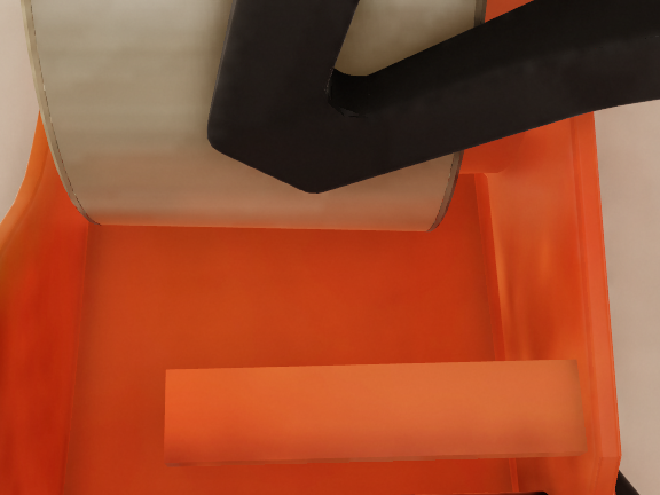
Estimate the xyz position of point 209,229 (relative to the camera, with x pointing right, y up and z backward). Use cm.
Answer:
(-2.0, 0.3, -16.6)

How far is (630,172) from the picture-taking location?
176 millimetres

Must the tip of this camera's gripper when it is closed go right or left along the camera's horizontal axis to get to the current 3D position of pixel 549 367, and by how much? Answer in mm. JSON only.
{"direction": "right", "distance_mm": 27}

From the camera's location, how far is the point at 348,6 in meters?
0.086

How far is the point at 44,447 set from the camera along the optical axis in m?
0.134

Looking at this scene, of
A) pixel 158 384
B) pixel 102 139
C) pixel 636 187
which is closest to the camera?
pixel 102 139

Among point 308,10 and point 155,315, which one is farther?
point 155,315

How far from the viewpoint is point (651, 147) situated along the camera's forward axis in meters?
0.178

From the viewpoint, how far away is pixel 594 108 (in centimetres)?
9.4

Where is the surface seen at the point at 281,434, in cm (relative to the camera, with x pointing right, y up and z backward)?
(-0.5, -1.8, -9.8)

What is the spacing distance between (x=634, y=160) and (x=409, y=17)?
8.9 cm

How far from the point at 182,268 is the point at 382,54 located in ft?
0.235

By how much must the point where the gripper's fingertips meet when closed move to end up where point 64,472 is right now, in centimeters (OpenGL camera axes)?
(-3.2, -0.5, -1.0)

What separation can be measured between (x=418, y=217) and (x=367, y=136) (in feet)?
0.084

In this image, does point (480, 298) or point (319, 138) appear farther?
point (480, 298)

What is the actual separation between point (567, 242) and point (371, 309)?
6.1 cm

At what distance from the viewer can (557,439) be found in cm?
9.8

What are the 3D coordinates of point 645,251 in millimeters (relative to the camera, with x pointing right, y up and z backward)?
(52, -1, -170)

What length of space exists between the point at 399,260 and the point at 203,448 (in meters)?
0.073

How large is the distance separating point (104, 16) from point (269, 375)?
38 millimetres

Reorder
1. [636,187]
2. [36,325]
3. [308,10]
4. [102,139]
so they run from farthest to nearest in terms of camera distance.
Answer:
1. [636,187]
2. [36,325]
3. [102,139]
4. [308,10]

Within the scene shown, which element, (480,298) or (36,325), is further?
(480,298)

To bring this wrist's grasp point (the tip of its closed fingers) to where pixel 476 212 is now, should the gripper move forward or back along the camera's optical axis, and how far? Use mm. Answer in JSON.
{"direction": "forward", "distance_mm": 33}

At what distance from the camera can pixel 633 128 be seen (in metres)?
0.179

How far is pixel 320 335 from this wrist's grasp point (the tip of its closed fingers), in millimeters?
27

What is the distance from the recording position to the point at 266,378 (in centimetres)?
10.0

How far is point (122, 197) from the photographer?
120mm
